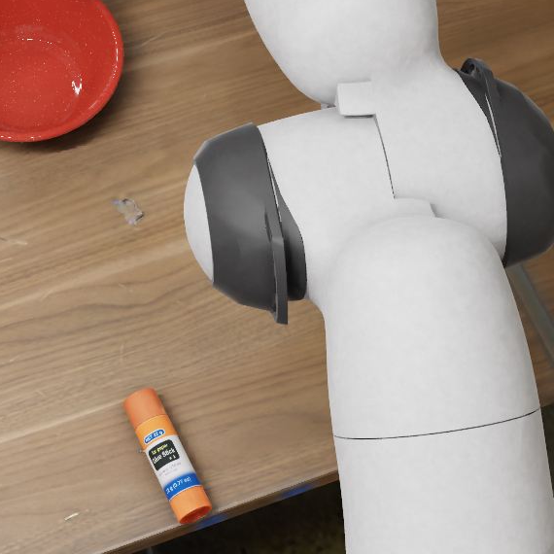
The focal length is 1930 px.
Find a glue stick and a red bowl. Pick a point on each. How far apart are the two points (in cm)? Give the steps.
Glue stick: pixel (187, 502), depth ≈ 143.2 cm
Red bowl: pixel (23, 42), depth ≈ 164.7 cm
Gap across the image ≈ 38.2 cm
Depth gap = 164.7 - 143.2 = 21.5 cm
Straight-line distance = √(gap across the image² + depth gap²) = √(38.2² + 21.5²) = 43.8 cm
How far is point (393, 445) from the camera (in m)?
0.98
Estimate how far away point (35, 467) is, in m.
1.47
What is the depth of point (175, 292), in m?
1.54
